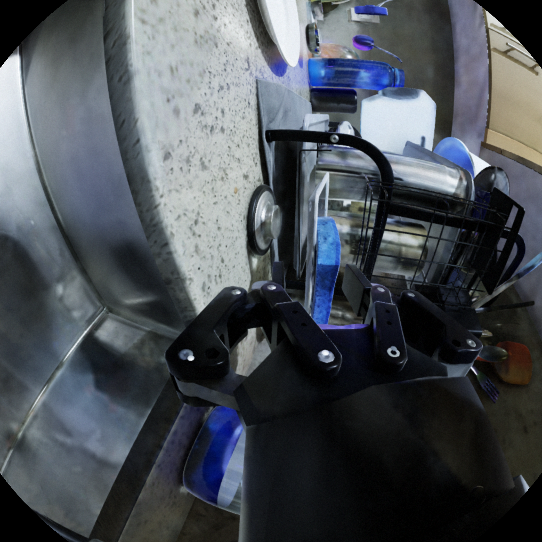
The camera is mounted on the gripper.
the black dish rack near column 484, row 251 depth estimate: 8.2 inches
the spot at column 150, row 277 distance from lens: 6.3 inches
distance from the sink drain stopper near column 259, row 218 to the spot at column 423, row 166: 8.7 inches
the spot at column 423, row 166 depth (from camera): 9.1 inches
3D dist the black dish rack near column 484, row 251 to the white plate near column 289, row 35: 17.1 inches
